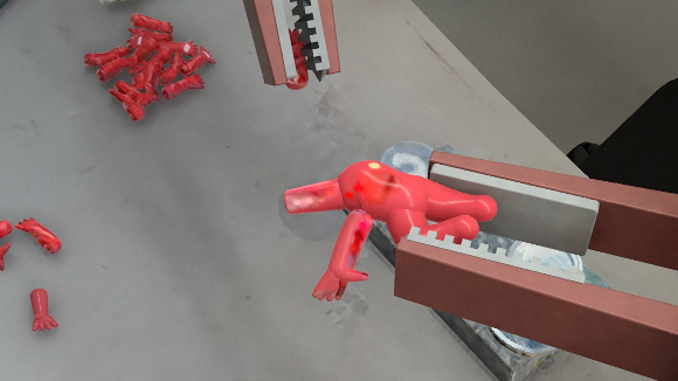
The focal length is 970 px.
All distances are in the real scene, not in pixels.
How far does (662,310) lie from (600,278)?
200 millimetres

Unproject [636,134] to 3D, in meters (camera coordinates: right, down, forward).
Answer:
(0.320, -0.060, 1.041)

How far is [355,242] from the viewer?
223 mm

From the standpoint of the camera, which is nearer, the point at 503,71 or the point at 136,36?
the point at 136,36

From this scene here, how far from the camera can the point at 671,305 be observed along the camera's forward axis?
20.7 cm

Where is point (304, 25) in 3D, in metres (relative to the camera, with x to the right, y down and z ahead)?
(-0.010, -0.047, 0.274)

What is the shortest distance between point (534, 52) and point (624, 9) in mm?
200

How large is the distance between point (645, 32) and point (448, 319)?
53.00 inches

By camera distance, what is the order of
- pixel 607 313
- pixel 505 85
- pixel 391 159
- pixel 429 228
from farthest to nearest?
pixel 505 85, pixel 391 159, pixel 429 228, pixel 607 313

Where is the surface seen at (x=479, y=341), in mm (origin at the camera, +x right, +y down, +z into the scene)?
(56, 61, 387)

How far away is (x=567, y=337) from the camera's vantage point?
218 millimetres

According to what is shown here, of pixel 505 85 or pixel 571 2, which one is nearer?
pixel 505 85

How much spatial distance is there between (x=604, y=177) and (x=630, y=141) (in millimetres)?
61

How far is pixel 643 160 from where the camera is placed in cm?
101.7

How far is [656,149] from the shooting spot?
40.47 inches

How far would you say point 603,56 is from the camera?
5.198ft

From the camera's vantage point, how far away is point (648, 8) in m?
1.662

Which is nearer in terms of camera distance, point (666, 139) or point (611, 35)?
point (666, 139)

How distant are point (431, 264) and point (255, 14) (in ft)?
0.306

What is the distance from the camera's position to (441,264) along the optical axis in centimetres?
21.7

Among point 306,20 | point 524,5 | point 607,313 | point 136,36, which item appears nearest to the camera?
point 607,313

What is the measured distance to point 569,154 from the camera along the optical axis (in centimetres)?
122.7

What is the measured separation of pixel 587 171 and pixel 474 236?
816mm
